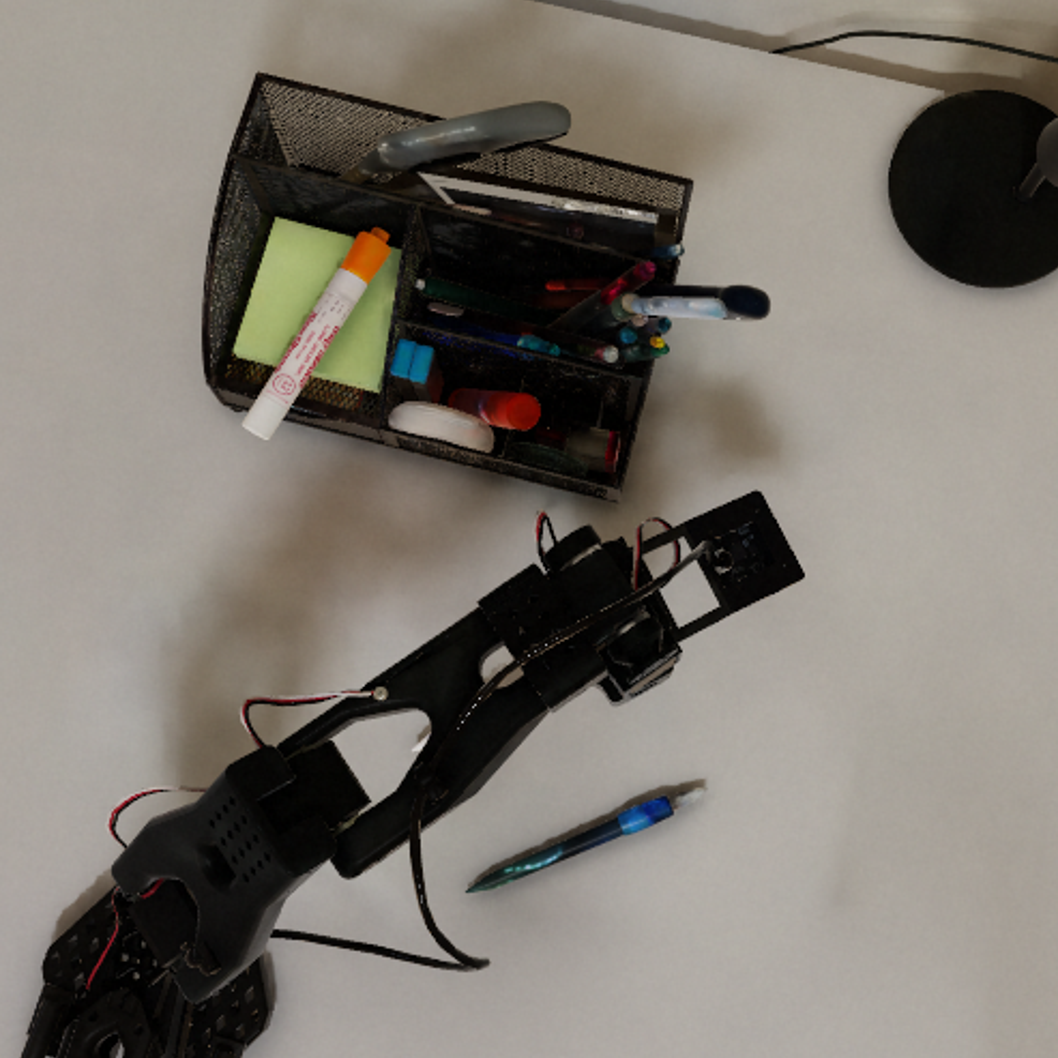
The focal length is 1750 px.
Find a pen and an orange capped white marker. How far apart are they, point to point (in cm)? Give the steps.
Pen: pixel (526, 865), depth ≈ 87.3 cm
Orange capped white marker: pixel (265, 406), depth ≈ 85.3 cm
Gap across the image ≈ 26.1 cm
Depth gap = 87.3 − 85.3 = 2.0 cm
Total distance = √(gap across the image² + depth gap²) = √(26.1² + 2.0²) = 26.2 cm
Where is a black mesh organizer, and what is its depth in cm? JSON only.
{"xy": [322, 200], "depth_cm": 86.9}
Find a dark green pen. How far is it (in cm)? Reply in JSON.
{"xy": [443, 290], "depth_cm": 88.0}
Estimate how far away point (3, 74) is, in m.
0.970
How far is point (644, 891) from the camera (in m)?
0.882
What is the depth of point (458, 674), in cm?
69.4
